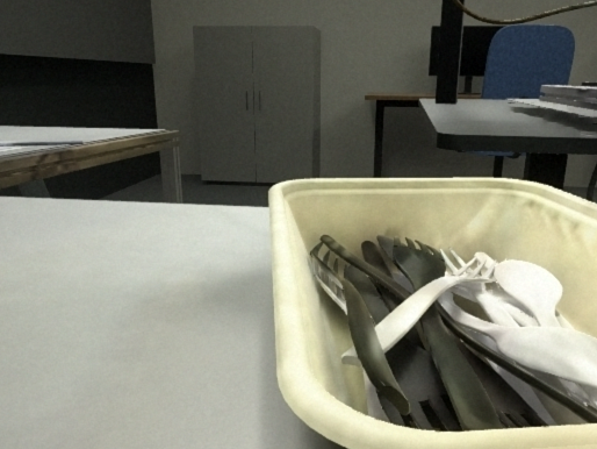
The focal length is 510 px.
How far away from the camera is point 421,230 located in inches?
11.07

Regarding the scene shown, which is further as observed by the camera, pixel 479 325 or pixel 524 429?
pixel 479 325

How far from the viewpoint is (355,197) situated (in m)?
0.281

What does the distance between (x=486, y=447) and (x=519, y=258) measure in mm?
209

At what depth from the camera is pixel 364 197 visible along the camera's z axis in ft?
0.922

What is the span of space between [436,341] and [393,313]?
0.065ft

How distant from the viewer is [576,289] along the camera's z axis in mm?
217

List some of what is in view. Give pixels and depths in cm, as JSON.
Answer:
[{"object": "white plastic spoon", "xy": [532, 280], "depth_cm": 20.5}, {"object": "black plastic cutlery", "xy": [369, 342], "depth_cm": 12.3}, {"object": "white plastic fork", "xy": [397, 330], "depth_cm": 15.3}, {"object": "black plastic utensil", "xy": [547, 389], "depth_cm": 12.8}, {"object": "black plastic fork", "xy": [441, 347], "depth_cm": 14.5}]

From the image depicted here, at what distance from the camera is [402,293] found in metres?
0.196

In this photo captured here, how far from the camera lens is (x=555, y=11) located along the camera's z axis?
530 mm

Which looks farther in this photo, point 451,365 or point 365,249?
point 365,249

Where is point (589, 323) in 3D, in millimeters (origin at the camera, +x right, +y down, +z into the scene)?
(120, 41, 203)

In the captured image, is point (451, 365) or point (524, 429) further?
point (451, 365)

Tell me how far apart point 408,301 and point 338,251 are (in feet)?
0.246

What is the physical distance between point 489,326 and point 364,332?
0.248ft

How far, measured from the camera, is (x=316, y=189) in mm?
281

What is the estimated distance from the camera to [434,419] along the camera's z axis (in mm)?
143

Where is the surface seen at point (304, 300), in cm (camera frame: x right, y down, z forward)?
(0.2, 2.1, 14.2)
